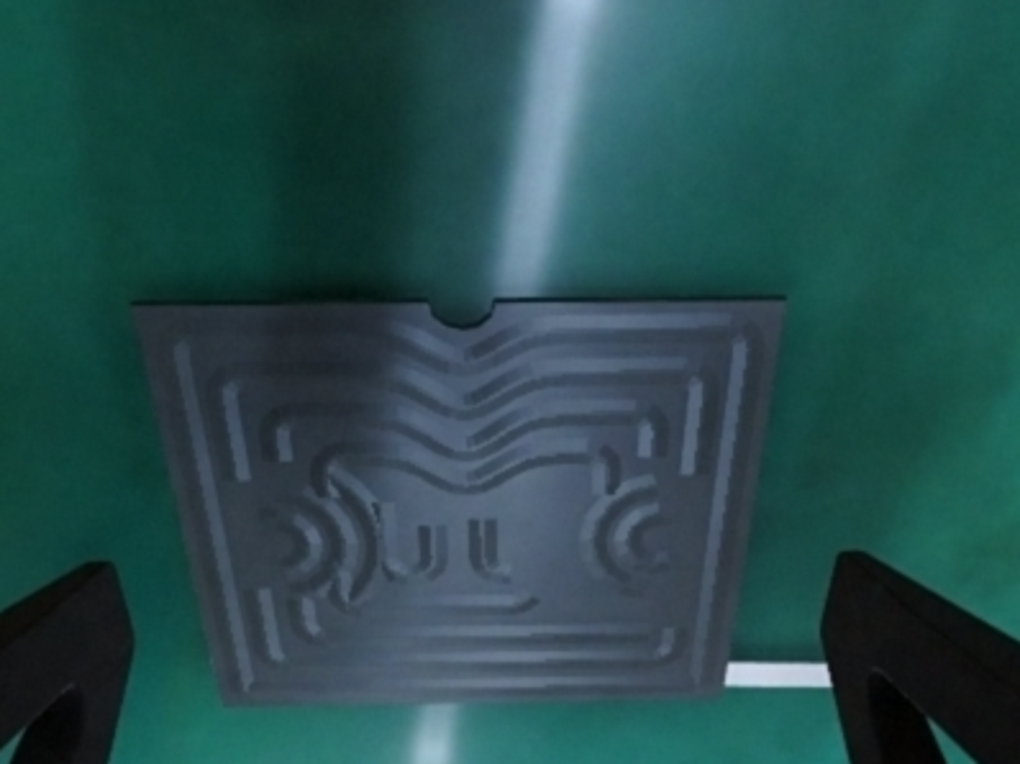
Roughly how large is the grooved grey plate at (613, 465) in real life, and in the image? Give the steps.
Physical size ≈ 8.0 cm
Opposite edges: (174, 504), (755, 498)
Size in pixels = √((755 − 174)² + (504 − 498)²) = 581 px
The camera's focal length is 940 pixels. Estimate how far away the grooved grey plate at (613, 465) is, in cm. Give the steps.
Distance = focal length × physical size / size in pixels = 940 × 8.0 / 581 = 12.9 cm
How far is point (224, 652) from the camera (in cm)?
14.2
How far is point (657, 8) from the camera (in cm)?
9.9
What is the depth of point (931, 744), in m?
0.104
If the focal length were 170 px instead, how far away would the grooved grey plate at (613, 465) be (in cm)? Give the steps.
Distance = focal length × physical size / size in pixels = 170 × 8.0 / 581 = 2.3 cm
